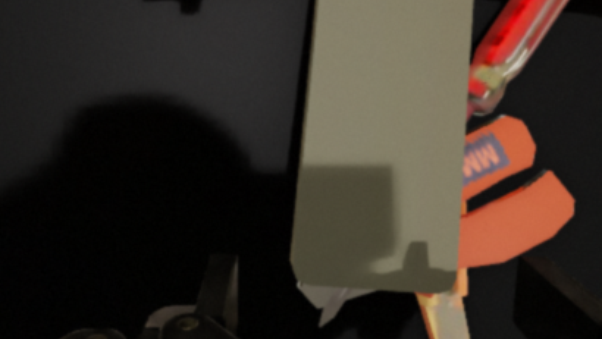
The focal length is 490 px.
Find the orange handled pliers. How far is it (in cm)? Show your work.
Pixel: (505, 231)
Opposite edges: (497, 199), (525, 250)
Apparent size = √((525 - 497)² + (250 - 199)²) = 58 px
Actual size ≈ 3.2 cm
Depth = focal length × actual size / apparent size = 490 × 3.2 / 58 = 27.0 cm
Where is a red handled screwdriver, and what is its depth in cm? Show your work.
Pixel: (544, 8)
Opposite edges: (490, 26), (531, 54)
Apparent size = √((531 - 490)² + (54 - 26)²) = 50 px
Actual size ≈ 2.6 cm
Depth = focal length × actual size / apparent size = 490 × 2.6 / 50 = 25.5 cm
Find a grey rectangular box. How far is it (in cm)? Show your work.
Pixel: (410, 185)
Opposite edges: (303, 112), (465, 128)
Apparent size = √((465 - 303)² + (128 - 112)²) = 163 px
Actual size ≈ 7.8 cm
Depth = focal length × actual size / apparent size = 490 × 7.8 / 163 = 23.4 cm
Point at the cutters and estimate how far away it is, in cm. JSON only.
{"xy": [444, 326], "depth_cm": 28.4}
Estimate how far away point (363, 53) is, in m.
0.24
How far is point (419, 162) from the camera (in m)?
0.23
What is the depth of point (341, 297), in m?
0.25
